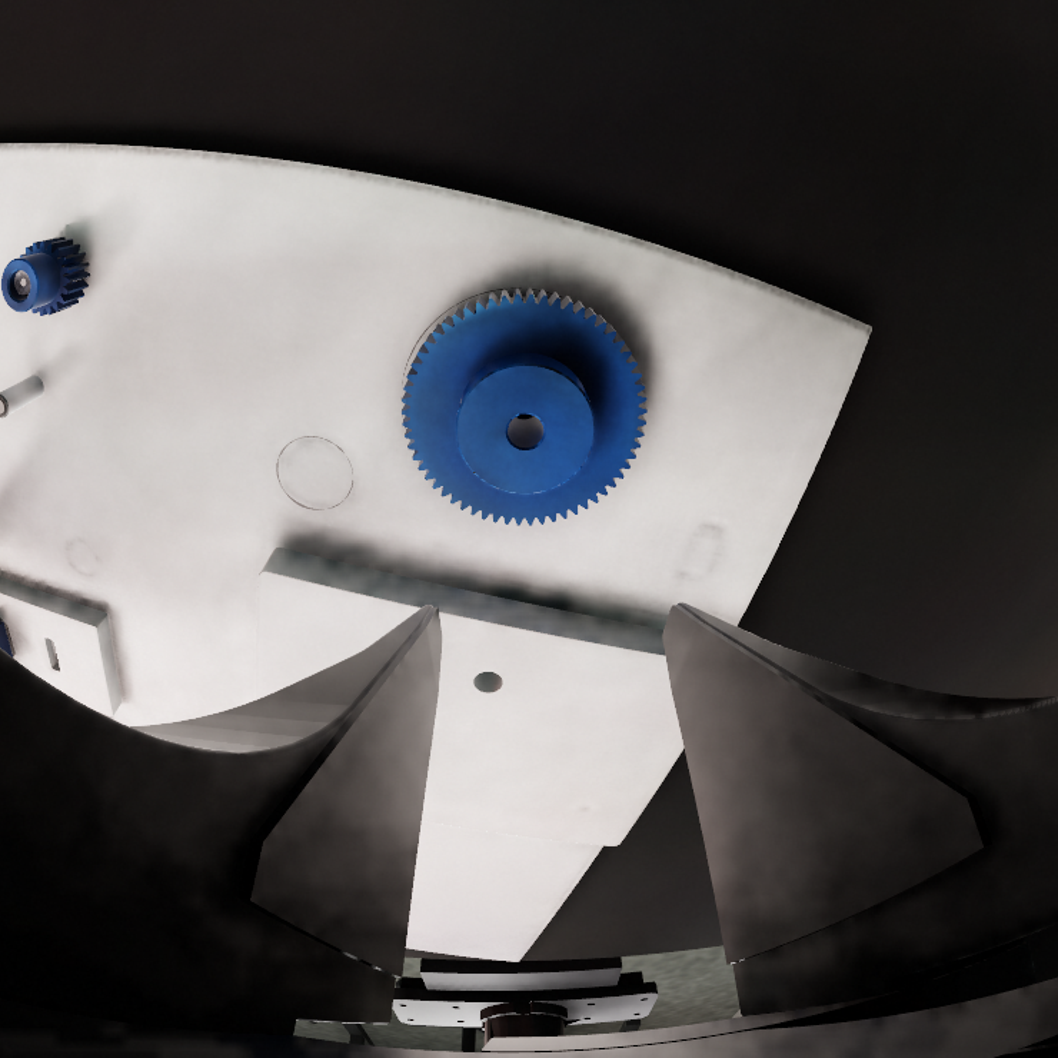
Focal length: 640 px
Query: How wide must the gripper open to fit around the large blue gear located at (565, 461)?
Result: around 6.1 cm
